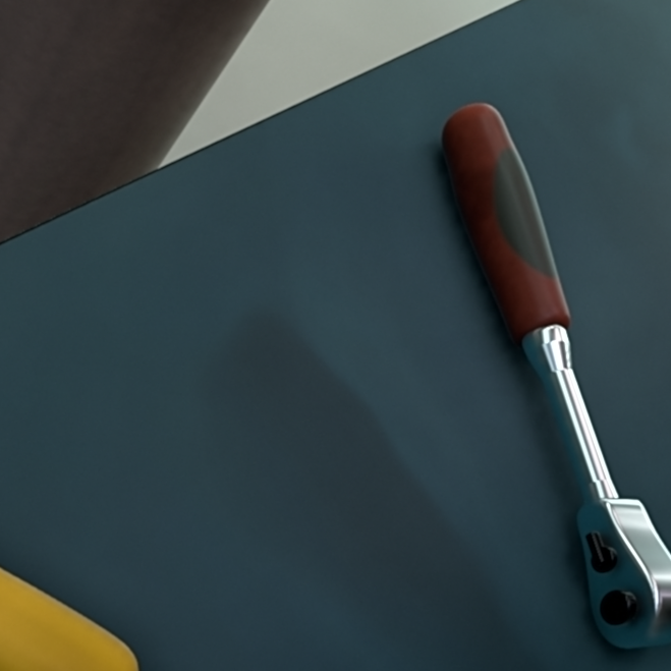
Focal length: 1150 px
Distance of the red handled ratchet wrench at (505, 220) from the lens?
Its depth is about 39.2 centimetres.
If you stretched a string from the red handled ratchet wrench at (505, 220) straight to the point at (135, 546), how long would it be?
Straight line: 18.1 centimetres.
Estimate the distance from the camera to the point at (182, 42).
Roughly 45.3 centimetres.
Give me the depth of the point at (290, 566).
Somewhere near 29.7 centimetres.
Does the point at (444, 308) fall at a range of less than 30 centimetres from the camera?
No.
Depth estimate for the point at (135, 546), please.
I'd estimate 27.7 centimetres.
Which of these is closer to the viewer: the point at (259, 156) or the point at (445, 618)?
the point at (445, 618)
